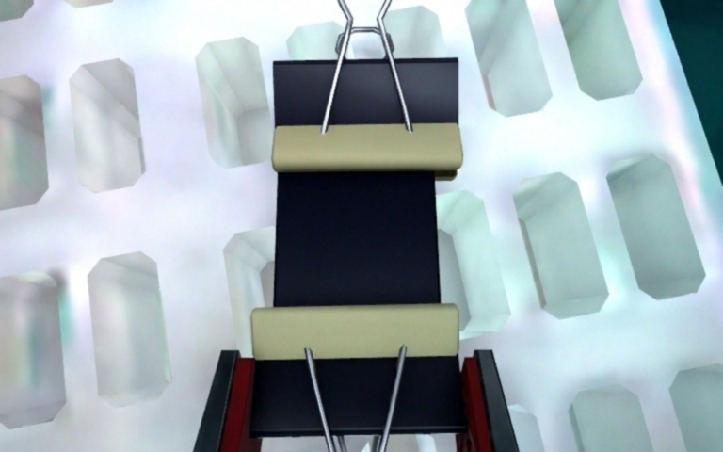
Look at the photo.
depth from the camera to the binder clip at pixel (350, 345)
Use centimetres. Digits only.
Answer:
11.1
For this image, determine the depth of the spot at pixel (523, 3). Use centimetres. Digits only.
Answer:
17.0
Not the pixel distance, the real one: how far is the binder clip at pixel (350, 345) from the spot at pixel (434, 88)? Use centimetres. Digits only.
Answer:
5.9
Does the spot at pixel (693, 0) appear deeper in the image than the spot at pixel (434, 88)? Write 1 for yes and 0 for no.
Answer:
1
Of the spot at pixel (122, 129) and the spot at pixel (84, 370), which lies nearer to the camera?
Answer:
spot at pixel (84, 370)
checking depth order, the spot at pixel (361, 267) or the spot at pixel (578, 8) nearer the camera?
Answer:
spot at pixel (361, 267)
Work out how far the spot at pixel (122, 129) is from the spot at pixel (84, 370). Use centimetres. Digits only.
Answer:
8.9
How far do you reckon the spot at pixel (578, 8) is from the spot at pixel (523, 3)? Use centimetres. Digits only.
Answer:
2.8
